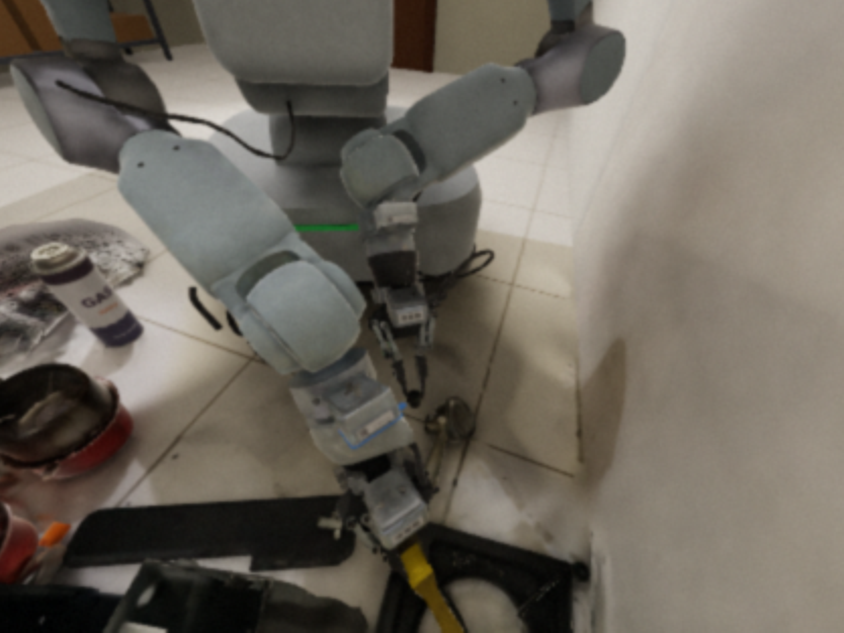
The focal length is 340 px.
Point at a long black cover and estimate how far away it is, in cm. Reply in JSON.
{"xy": [258, 524], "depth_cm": 42.8}
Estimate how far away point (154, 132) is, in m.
0.33
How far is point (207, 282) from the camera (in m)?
0.28
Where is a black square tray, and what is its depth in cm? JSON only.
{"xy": [521, 567], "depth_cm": 41.4}
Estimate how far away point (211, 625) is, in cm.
24.9
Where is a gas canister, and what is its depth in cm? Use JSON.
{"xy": [102, 314], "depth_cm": 56.8}
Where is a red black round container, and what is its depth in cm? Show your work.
Pixel: (88, 427)
Edge pixels: (20, 372), (72, 477)
Span in pixels = sqrt((72 - 20)^2 + (477 - 372)^2) = 117 px
Actual span: about 15.4 cm
Depth = focal length * actual span / span in pixels = 340 * 15.4 / 117 = 44.8 cm
